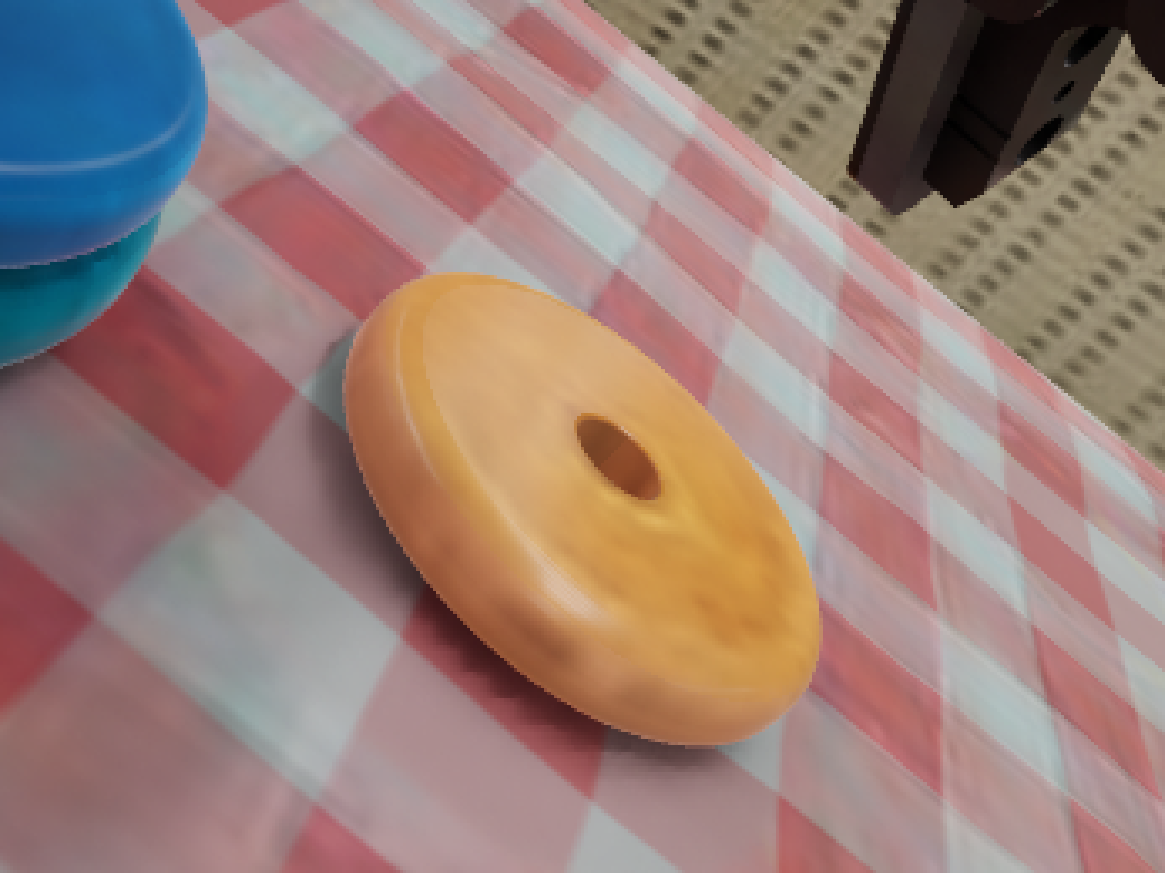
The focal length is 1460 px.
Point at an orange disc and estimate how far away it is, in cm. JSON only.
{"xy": [505, 458], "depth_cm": 20.2}
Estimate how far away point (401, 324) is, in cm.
21.4
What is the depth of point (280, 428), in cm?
20.4
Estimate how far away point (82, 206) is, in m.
0.161
